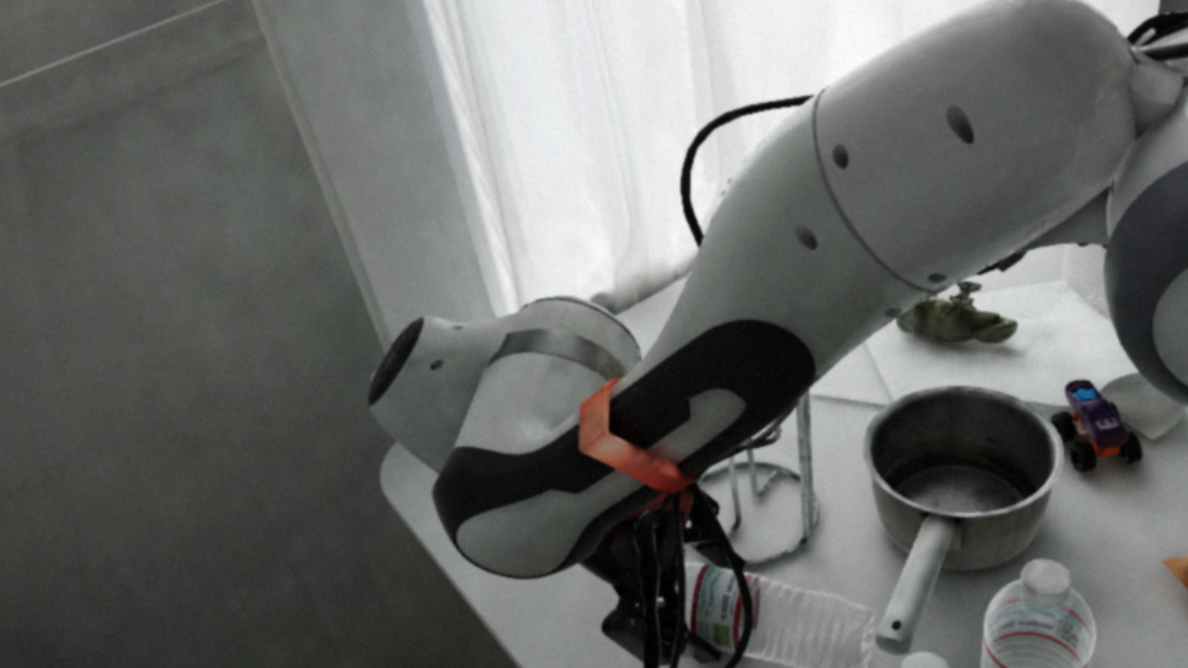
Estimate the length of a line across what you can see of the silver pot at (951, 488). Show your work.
Real size ≈ 12.6 cm
Edge pixels: (882, 523), (1045, 512)
Size in pixels = √((1045 - 882)² + (523 - 512)²) = 163 px
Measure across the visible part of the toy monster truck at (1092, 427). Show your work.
Real size ≈ 7.4 cm
Edge pixels: (1070, 382), (1107, 456)
Size in pixels = √((1107 - 1070)² + (456 - 382)²) = 83 px
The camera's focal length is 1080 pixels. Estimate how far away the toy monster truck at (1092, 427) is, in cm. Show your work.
Depth = focal length × real size / size in pixels = 1080 × 7.4 / 83 = 96.3 cm
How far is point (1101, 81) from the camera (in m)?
0.411
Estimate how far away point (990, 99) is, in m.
0.418
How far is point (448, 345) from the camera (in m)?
0.680
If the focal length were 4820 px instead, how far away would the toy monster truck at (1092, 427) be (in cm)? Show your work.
Depth = focal length × real size / size in pixels = 4820 × 7.4 / 83 = 429.7 cm
